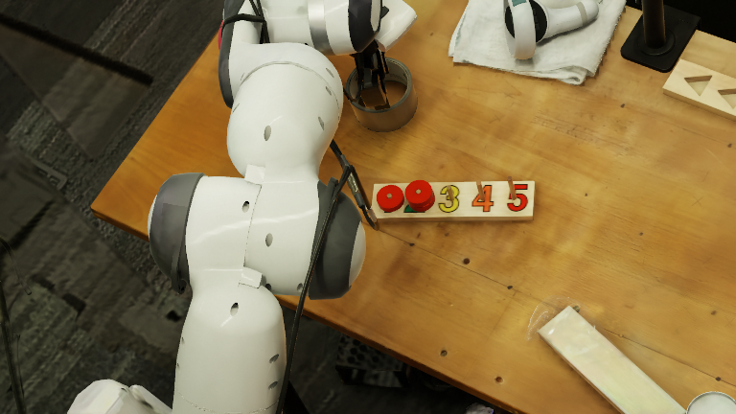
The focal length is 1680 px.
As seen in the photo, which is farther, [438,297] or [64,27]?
[64,27]

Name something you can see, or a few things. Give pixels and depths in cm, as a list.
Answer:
- grey tape roll [401, 73]: 229.3 cm
- white handheld controller [522, 14]: 222.4 cm
- wooden number board [511, 201]: 217.6 cm

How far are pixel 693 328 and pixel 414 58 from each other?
22.33 inches

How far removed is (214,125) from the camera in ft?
7.714

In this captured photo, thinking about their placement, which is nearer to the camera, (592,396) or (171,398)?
(592,396)

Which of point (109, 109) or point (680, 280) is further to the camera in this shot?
point (109, 109)

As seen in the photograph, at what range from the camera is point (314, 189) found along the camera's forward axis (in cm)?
166.3

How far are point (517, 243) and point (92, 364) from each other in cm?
127.9

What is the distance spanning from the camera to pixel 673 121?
86.82 inches

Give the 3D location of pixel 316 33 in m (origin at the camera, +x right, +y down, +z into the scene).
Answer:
(-0.059, -0.201, 1.941)

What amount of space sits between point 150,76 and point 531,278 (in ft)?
5.191

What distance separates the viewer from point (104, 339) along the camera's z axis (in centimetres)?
320.9

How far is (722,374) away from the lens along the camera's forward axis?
6.595ft

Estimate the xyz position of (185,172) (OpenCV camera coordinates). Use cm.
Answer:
(-25.2, -4.8, 232.0)

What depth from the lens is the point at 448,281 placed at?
2.149 m

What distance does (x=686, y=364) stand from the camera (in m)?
2.026

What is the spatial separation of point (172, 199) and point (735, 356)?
29.76 inches

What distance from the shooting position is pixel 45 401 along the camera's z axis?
3166 millimetres
